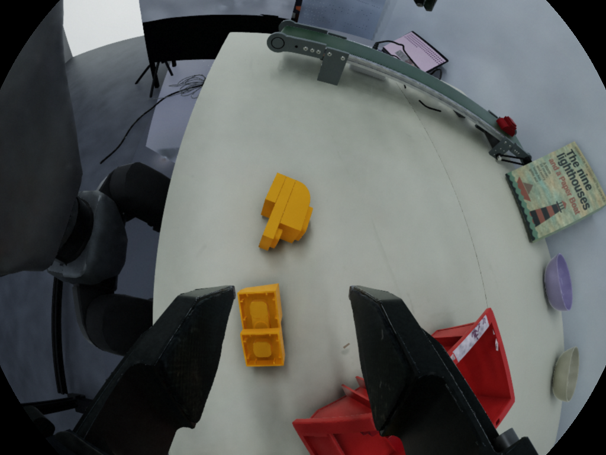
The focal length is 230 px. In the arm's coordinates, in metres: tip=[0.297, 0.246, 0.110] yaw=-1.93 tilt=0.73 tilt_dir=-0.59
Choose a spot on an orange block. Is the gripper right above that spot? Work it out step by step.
Orange block: pixel (261, 322)
Where the gripper would land: (273, 308)
Error right in the image: about -0.009 m
Error up in the image: about -0.011 m
Image right, in the arm's axes = (cos(yaw), sin(yaw)) = (cos(-1.93), sin(-1.93)) = (-0.352, -0.936)
Image up, in the arm's axes = (-sin(yaw), cos(yaw)) = (0.936, -0.352)
Move = error right * image right + error up * image up = -0.009 * (-0.352, -0.936) + (-0.011) * (0.936, -0.352) = (-0.007, 0.012) m
New position = tip + move = (0.297, 0.246) + (-0.007, 0.012) = (0.290, 0.258) m
Distance to move = sqrt((-0.007)^2 + 0.012^2) = 0.014 m
Lined up (within 0.02 m)? 0.014 < 0.02, so yes
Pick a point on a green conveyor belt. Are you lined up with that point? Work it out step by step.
Green conveyor belt: pixel (320, 45)
Where the gripper would land: (273, 308)
Error right in the image: about 0.039 m
Error up in the image: about 0.369 m
Image right, in the arm's axes = (cos(yaw), sin(yaw)) = (cos(-1.93), sin(-1.93)) = (-0.352, -0.936)
Image up, in the arm's axes = (-sin(yaw), cos(yaw)) = (0.936, -0.352)
Move = error right * image right + error up * image up = 0.039 * (-0.352, -0.936) + 0.369 * (0.936, -0.352) = (0.332, -0.166) m
New position = tip + move = (0.297, 0.246) + (0.332, -0.166) = (0.629, 0.080) m
Distance to move = sqrt(0.332^2 + (-0.166)^2) = 0.371 m
Lined up (within 0.02 m)? 0.371 >= 0.02, so no
